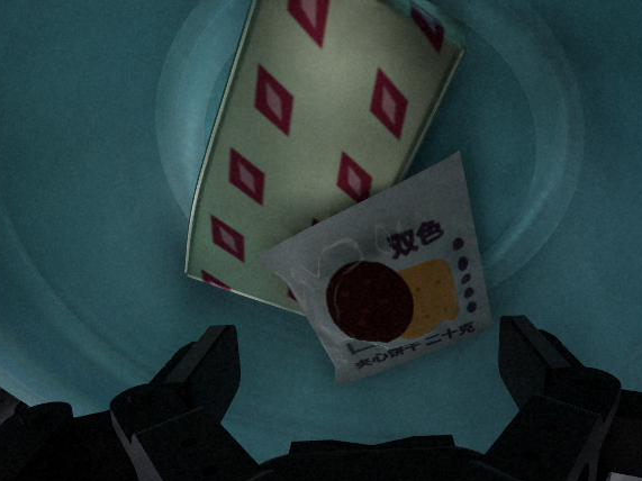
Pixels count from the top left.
hand-frame displacement to the surface at (112, 392) - 4 in to the left, 1 in down and 1 in forward
claw alignment to the surface at (618, 255) - 4 in to the right and 1 in up
the white snack packet at pixel (401, 289) left-right relation to gripper - right
jaw tip to the surface at (237, 314) distance - 4 in
